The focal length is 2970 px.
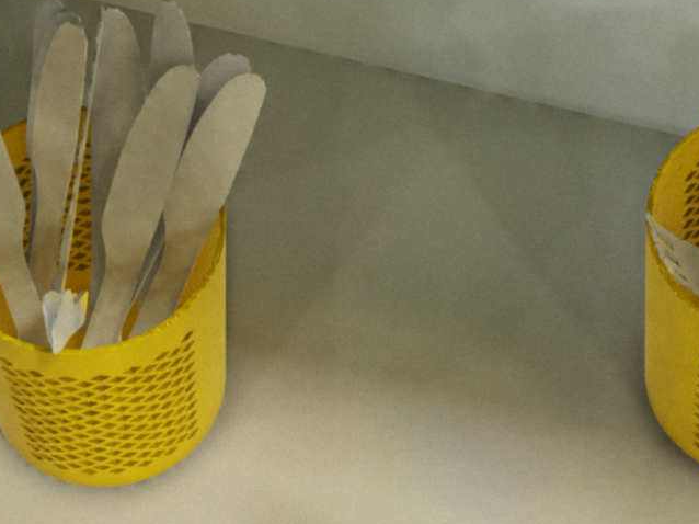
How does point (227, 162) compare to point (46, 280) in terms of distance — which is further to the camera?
point (46, 280)

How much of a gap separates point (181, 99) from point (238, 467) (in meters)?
0.15

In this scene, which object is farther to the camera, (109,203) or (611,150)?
(611,150)

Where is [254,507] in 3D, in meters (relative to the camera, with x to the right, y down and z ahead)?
(-0.033, 0.085, 1.030)

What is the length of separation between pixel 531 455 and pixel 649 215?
0.12 metres

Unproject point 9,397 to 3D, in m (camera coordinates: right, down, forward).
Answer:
(-0.114, 0.045, 0.993)

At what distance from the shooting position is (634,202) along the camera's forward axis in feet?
3.59

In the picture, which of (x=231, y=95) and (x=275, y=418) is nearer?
(x=231, y=95)

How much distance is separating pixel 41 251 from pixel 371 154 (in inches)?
5.91

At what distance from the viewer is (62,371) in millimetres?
957

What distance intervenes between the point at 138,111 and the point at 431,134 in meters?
0.16

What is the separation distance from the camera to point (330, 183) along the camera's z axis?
1.10m

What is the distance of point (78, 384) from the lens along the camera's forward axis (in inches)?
38.01

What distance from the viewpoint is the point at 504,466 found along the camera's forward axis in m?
1.04

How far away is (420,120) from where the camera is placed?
1.12m

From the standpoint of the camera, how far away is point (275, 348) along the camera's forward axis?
1.06 meters

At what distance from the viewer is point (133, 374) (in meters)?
0.96
